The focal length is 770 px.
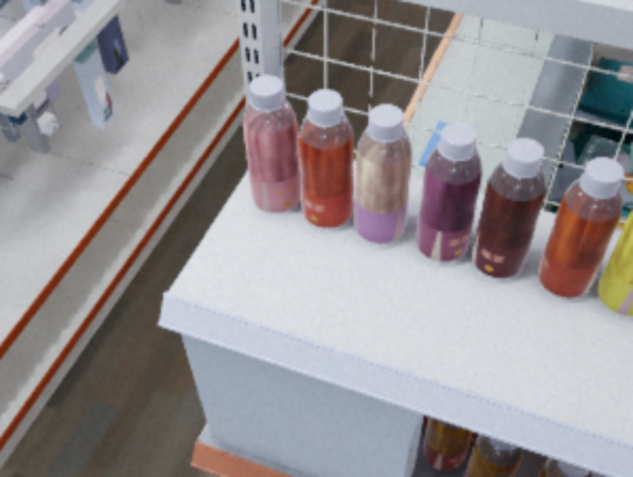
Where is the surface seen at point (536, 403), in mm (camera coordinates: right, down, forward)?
(232, 174, 791)

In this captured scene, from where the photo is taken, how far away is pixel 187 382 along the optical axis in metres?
2.398

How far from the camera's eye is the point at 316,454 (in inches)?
40.45

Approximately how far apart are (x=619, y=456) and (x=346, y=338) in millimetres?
310

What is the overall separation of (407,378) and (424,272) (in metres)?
0.154

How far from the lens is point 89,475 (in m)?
2.193

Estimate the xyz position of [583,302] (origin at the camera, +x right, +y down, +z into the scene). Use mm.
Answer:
(307, 74, 878)

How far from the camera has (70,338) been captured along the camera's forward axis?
2.369 meters

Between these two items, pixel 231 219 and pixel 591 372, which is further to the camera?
pixel 231 219

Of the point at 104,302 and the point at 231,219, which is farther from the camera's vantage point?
the point at 104,302

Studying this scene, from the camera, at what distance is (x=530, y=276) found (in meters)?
0.905

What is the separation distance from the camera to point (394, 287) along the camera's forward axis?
0.900 meters

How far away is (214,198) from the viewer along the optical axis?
2.938 meters

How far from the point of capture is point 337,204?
3.054ft

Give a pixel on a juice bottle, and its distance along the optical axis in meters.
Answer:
(511, 183), 0.803 meters

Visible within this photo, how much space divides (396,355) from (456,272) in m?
0.139

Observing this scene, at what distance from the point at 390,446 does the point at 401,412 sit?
0.299 feet
